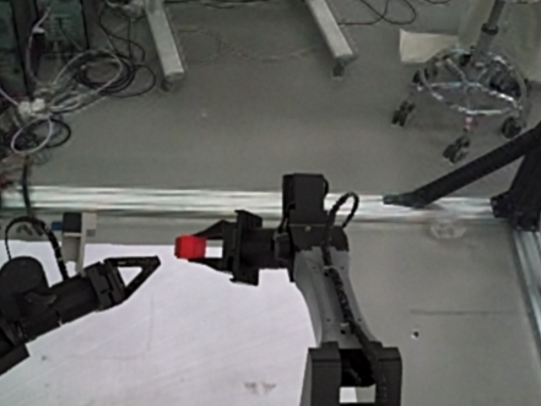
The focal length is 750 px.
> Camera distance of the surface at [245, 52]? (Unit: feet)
9.1 ft
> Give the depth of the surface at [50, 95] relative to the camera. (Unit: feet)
8.2 ft
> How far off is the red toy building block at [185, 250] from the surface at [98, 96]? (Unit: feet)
5.1 ft
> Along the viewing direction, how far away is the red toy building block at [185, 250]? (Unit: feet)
3.5 ft
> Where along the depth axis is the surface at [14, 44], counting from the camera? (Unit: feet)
7.6 ft
